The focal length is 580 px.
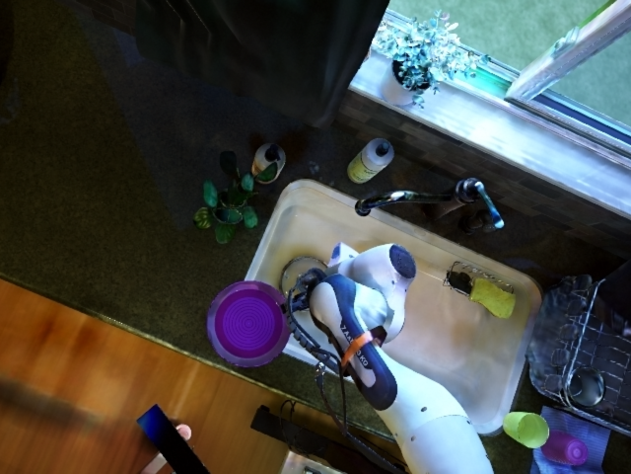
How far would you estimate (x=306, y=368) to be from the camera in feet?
4.363

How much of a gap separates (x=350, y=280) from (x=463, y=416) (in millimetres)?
282

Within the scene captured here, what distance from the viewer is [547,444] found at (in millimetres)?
1378

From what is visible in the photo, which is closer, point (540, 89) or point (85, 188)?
point (540, 89)

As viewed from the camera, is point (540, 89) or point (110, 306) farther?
point (110, 306)

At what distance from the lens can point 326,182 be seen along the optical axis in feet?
4.602

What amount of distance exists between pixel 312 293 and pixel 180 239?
1.482 feet

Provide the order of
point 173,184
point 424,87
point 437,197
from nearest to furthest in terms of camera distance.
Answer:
1. point 424,87
2. point 437,197
3. point 173,184

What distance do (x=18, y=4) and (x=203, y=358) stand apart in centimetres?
93.2

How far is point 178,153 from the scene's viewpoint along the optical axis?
52.99 inches

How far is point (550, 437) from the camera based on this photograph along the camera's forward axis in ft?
4.531

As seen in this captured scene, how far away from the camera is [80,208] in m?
1.287

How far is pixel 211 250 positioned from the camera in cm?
132.8

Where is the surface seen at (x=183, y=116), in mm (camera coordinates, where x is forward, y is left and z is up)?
(1361, 313, 287)

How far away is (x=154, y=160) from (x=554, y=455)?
3.784 feet

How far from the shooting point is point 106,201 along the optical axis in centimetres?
130.0

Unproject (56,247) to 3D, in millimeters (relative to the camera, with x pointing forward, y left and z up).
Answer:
(1266, 577, -23)
